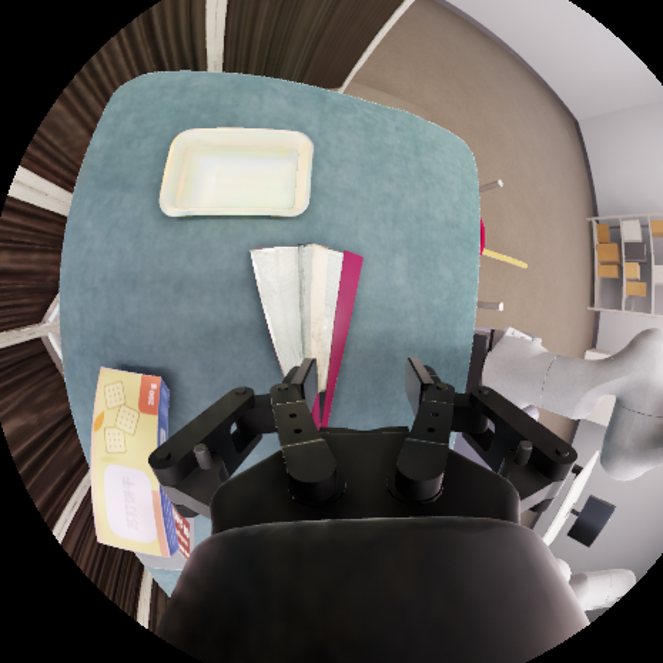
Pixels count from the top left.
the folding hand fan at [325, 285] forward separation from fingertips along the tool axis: 7.3 inches
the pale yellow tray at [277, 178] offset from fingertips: left: 4.3 inches; up: 7.1 inches; forward: 7.7 inches
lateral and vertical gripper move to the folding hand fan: left: 1.7 inches; up: 1.4 inches
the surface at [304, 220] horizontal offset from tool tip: left: 2.9 inches
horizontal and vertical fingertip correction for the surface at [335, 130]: left: 1.4 inches; up: 10.8 inches
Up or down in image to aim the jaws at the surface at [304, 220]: up
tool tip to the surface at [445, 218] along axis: 12.1 inches
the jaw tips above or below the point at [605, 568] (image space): above
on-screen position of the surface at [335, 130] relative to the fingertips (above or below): above
